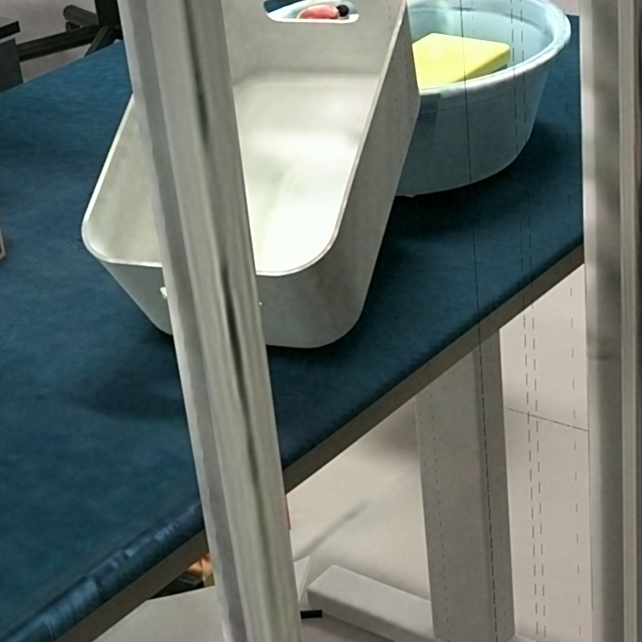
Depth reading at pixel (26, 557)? 861 millimetres.
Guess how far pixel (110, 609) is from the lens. 863 millimetres.
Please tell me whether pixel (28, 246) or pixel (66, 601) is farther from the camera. Pixel (28, 246).
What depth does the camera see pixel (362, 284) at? 1020 millimetres.
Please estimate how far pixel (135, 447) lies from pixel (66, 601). 139 millimetres.
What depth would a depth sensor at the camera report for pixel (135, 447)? 946 millimetres.
